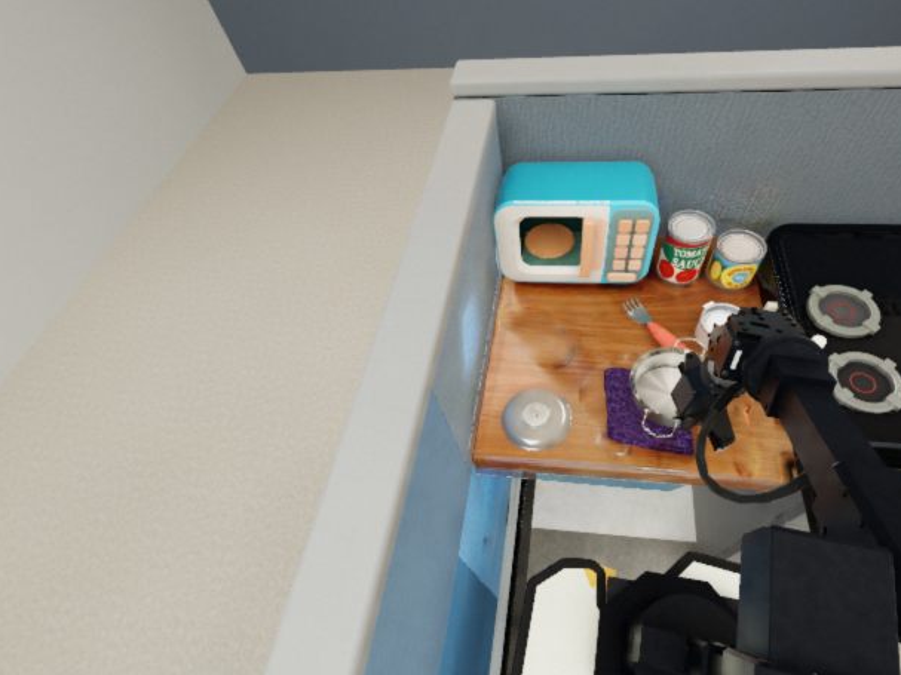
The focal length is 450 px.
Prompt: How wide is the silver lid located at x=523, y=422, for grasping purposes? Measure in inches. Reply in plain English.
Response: Measured across, the silver lid located at x=523, y=422 comes to 3.4 in.

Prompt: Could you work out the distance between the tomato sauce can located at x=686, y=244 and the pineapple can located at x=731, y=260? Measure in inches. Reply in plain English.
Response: Taking depth into account, the tomato sauce can located at x=686, y=244 and the pineapple can located at x=731, y=260 are 2.8 in apart.

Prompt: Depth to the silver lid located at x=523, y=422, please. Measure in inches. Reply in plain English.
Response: Seen from the camera, the silver lid located at x=523, y=422 lies at a depth of 23.0 in.

